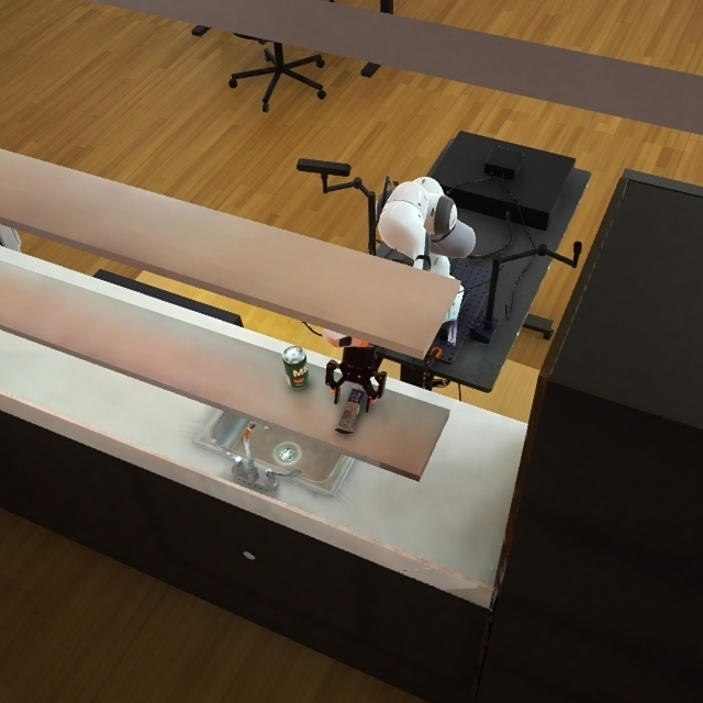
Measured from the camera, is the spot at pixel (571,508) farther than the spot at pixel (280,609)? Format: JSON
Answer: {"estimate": false}
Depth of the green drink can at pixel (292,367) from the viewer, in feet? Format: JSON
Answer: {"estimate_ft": 6.6}
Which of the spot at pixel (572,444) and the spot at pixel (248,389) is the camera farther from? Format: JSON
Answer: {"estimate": "spot at pixel (248,389)"}
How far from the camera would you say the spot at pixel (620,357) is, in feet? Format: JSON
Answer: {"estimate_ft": 5.1}
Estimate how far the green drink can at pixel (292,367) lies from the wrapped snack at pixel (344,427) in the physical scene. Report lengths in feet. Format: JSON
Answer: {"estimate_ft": 0.6}
